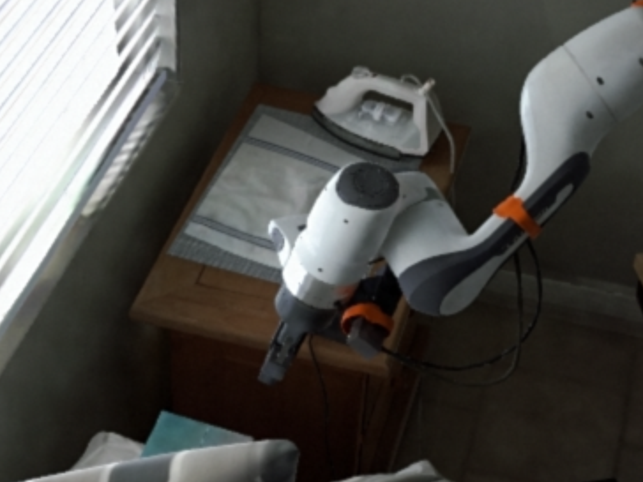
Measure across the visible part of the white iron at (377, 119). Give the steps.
Physical size ~ 14.4 cm
Edge pixels: (372, 154), (385, 76)
Size in pixels = sqrt((385 - 372)**2 + (154 - 76)**2) = 79 px
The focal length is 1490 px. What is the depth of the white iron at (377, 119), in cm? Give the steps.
Distance = focal length * physical size / size in pixels = 1490 * 14.4 / 79 = 271.6 cm
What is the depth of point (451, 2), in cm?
285.3
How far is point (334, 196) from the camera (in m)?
1.626
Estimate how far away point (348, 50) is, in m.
2.987
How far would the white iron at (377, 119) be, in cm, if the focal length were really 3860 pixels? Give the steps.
Distance = focal length * physical size / size in pixels = 3860 * 14.4 / 79 = 703.6 cm
